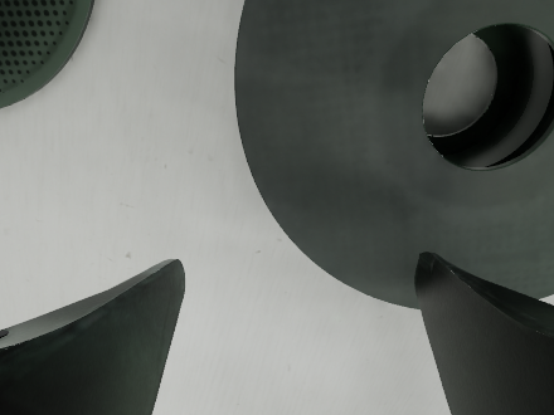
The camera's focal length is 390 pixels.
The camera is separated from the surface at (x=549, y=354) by 6.5 centimeters.
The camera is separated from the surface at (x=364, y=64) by 14.4 centimeters.
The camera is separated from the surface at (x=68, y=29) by 21.3 centimeters.
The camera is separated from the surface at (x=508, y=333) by 7.9 centimeters.
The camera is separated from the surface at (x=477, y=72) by 20.0 centimeters.
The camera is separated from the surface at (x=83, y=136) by 23.8 centimeters.
